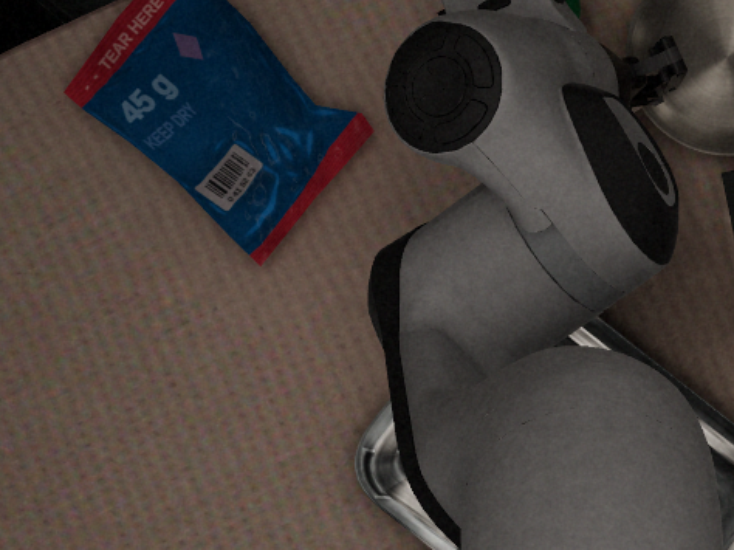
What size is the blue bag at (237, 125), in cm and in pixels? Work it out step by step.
Real span ≈ 19.1 cm
Edge pixels: (116, 19), (317, 195)
Span in the image = √((317 - 116)² + (195 - 19)²) = 267 px
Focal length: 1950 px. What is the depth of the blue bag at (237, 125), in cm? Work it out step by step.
Depth = focal length × real span / span in the image = 1950 × 19.1 / 267 = 139.5 cm
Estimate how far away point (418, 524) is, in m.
1.308
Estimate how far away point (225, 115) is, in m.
1.340
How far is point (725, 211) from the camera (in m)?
1.316
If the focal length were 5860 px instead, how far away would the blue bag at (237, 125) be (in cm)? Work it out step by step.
Depth = focal length × real span / span in the image = 5860 × 19.1 / 267 = 419.2 cm
